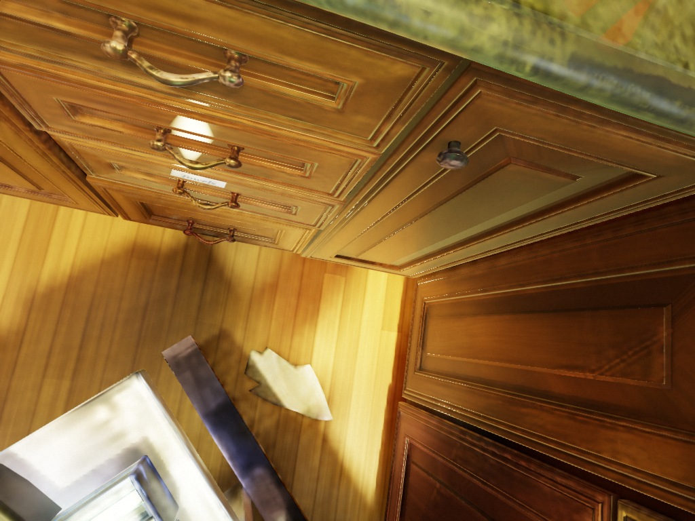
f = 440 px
From where this photo was taken, how far away is point [238, 357]?
about 1040 millimetres
What distance separates the paper at [292, 384] from the camera?
about 1058 millimetres
What's the camera's distance to point [204, 340]?
about 1026 millimetres
Straight-line distance, the paper at [292, 384] to point [204, 340]?
about 234 millimetres
If you stretched a string from point [349, 343] straight to point [238, 357], how long would it be?
about 274 millimetres
Point [18, 281] to point [216, 272], how far?
about 411 millimetres
